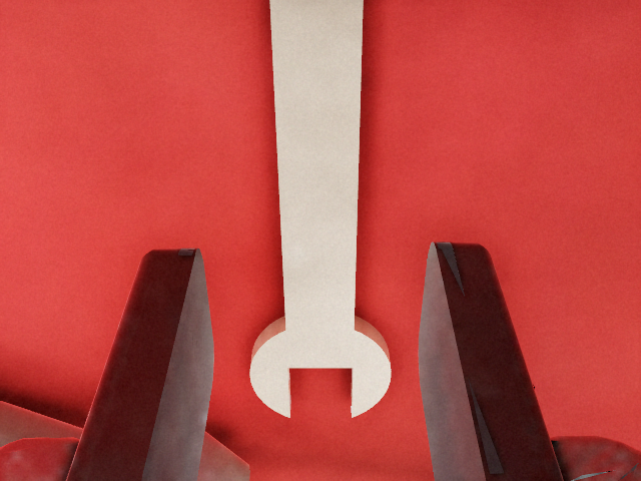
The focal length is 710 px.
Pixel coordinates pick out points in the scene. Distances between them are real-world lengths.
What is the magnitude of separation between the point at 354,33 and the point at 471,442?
0.05m

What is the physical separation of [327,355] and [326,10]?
5.7 centimetres

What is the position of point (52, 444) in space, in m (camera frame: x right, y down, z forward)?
(-0.023, 0.018, 0.062)

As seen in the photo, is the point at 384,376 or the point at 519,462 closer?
the point at 519,462

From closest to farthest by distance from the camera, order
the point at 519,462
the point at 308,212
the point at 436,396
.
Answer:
the point at 519,462, the point at 436,396, the point at 308,212

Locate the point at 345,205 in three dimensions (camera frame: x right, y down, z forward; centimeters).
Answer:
(0.3, -0.5, 10.0)

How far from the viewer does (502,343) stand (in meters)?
0.07

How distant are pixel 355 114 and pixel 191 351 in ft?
0.12

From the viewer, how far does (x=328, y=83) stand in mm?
90

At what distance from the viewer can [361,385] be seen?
122 mm

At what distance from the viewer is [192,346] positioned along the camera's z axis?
79 mm

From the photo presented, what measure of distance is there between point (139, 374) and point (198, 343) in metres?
0.02

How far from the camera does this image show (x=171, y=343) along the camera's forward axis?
70 mm

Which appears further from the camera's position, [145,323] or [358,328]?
[358,328]

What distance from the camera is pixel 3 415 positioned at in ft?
0.39

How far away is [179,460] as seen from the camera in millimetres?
72

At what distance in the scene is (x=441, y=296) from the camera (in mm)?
77
